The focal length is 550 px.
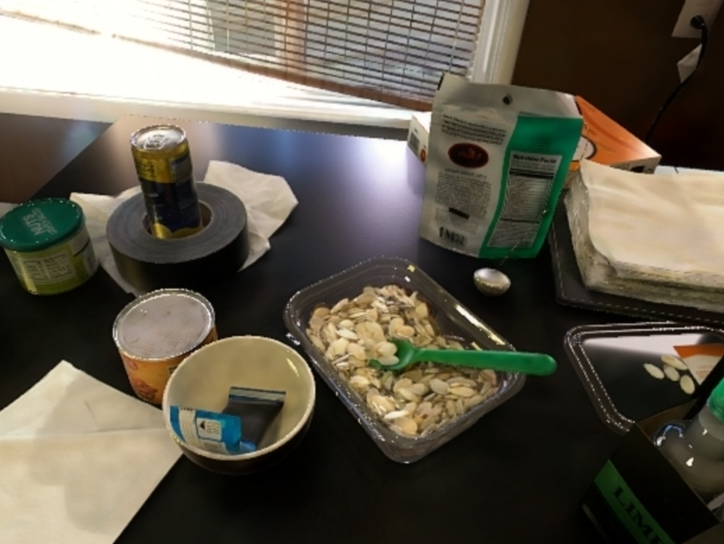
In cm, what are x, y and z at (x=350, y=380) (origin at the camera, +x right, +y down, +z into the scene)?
(-1.0, 8.8, 44.4)

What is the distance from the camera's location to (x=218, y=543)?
0.384 m

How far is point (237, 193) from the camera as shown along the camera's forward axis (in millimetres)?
727

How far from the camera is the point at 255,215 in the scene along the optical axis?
2.255 ft

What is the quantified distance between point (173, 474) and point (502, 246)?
0.418 metres

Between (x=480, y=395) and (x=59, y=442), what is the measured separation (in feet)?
1.114

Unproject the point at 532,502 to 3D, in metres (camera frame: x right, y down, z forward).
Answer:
(0.129, 0.176, 0.424)

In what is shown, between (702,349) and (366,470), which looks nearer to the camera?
(366,470)

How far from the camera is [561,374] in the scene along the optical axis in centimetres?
52.3

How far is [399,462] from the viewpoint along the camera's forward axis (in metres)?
0.443

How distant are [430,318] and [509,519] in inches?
6.97

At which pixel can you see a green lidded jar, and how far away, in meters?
(55,262), 0.544 meters

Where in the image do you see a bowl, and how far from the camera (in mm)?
(250, 357), 457 mm

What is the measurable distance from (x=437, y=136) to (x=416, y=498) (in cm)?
34.9

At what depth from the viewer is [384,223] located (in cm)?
69.5

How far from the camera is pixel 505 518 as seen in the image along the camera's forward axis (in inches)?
16.28

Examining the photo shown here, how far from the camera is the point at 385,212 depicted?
0.714m

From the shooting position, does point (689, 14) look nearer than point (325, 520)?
No

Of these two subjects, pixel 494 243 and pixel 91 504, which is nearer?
pixel 91 504
